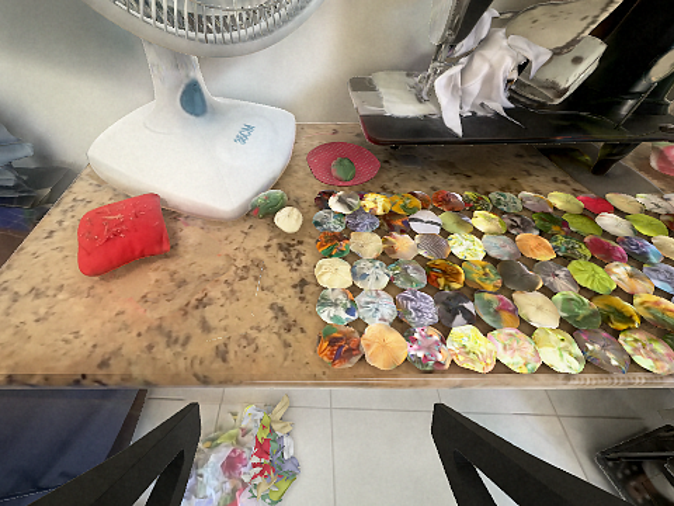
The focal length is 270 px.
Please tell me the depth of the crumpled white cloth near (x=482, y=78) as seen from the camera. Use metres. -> About 0.328 metres.
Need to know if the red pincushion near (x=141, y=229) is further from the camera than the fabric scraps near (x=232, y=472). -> no
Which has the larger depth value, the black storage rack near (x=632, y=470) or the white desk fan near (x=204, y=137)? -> It would be the black storage rack.
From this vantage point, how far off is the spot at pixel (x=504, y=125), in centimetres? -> Somewhere near 34.7 centimetres.
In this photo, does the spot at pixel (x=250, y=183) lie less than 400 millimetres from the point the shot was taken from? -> yes
